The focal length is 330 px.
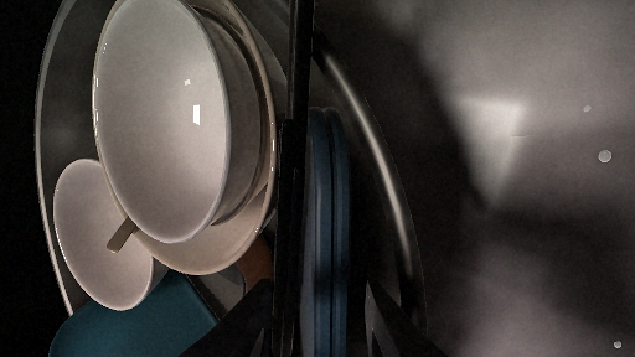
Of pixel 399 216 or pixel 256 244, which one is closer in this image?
pixel 399 216

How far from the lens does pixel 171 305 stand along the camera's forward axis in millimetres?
260

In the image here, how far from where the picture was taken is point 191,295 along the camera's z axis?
26.3 centimetres

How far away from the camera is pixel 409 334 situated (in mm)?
70

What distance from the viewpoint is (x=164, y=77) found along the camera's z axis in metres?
0.188

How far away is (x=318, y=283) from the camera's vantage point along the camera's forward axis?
9.5cm

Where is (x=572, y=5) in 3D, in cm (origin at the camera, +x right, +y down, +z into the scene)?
(9.3, -6.3, 12.0)

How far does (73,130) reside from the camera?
25.5cm

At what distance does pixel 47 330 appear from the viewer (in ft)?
1.029

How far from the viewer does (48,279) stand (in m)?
0.350

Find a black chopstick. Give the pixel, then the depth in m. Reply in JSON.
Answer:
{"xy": [287, 193], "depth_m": 0.126}

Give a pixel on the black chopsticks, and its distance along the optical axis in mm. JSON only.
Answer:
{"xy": [290, 14], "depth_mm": 95}

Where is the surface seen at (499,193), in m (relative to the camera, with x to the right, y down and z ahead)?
(0.080, 0.007, 0.144)

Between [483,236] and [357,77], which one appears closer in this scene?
[483,236]

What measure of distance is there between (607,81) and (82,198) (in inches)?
13.17

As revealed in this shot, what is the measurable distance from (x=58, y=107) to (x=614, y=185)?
328mm

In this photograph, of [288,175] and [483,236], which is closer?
[288,175]

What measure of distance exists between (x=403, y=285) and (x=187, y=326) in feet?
0.695

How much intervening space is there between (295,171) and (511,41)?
10.2 centimetres
